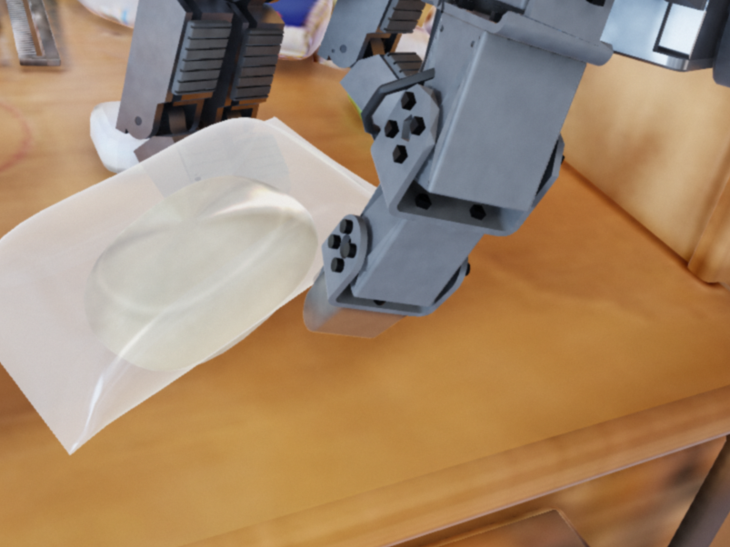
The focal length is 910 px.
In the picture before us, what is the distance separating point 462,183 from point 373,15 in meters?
0.14

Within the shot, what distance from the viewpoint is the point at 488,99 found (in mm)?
200

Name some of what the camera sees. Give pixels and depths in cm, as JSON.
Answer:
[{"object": "translucent packet", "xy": [201, 224], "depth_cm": 25.1}, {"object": "grey comb", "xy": [43, 33], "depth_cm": 48.9}]

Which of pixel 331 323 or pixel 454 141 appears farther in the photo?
pixel 331 323

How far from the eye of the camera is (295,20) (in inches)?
19.78

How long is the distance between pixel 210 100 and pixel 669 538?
0.878 feet

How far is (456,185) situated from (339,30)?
14.4 centimetres

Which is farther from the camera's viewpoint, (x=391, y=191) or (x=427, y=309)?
(x=427, y=309)

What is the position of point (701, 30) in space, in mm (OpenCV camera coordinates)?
(78, -57, 212)

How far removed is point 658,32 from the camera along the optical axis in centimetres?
21.2

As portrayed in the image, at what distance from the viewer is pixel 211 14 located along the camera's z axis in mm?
299

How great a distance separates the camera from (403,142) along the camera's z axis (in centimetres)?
20.9

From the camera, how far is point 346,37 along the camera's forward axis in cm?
32.9

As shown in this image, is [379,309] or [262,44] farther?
[262,44]

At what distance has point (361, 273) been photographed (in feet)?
0.77

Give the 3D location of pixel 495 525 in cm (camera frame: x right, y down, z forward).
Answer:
(4.5, 8.7, 31.4)

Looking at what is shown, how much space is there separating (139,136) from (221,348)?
9.1 cm

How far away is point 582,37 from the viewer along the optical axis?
0.19 metres
